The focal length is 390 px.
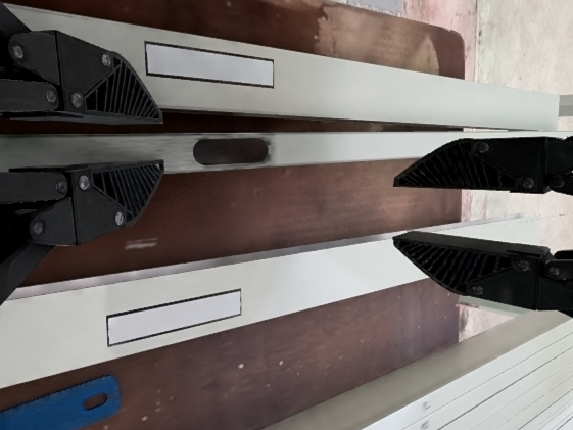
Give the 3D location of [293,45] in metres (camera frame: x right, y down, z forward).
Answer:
(0.004, -0.118, 0.264)

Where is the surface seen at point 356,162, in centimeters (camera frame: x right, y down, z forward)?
(5.5, -4.2, 30.9)

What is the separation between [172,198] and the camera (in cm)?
23.1

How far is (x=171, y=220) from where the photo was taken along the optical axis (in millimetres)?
232

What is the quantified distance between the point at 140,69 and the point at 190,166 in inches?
2.20

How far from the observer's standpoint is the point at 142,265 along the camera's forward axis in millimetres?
226

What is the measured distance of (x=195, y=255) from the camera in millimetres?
244

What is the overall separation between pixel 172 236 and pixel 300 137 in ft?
0.32

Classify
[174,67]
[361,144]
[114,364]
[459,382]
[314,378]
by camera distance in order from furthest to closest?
[459,382] → [314,378] → [361,144] → [114,364] → [174,67]

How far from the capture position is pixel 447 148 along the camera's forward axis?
19.4 cm

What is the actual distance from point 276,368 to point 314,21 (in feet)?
0.82

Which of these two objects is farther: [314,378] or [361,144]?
[314,378]

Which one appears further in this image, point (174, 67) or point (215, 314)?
point (215, 314)

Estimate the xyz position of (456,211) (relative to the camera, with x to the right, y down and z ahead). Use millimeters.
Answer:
(168, -4, 391)

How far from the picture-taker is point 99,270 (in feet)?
0.70

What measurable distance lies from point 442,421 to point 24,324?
1.081 feet

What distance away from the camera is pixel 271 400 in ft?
0.95

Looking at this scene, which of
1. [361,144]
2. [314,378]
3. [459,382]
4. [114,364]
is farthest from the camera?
[459,382]

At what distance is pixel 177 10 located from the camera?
0.715 feet

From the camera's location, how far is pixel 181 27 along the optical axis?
221 millimetres

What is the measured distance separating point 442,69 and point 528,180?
8.76 inches

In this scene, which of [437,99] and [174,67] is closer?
[174,67]

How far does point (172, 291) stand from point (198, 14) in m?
0.16
